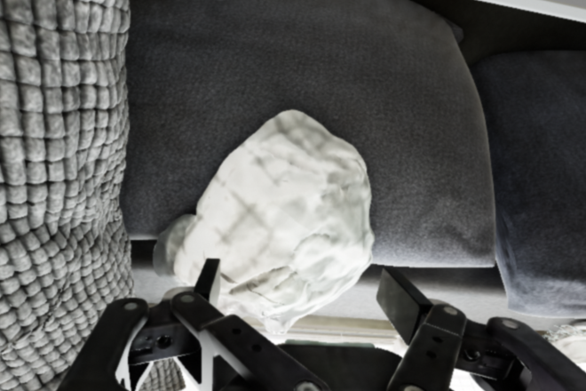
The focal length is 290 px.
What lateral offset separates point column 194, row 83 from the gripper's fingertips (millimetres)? left: 84 mm
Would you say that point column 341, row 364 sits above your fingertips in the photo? no
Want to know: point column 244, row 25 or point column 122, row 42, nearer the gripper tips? point column 122, row 42
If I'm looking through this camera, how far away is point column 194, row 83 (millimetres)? 288 mm
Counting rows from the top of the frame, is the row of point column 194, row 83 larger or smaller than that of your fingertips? smaller
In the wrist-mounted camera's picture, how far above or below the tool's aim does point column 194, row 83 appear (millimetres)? up: 116 mm
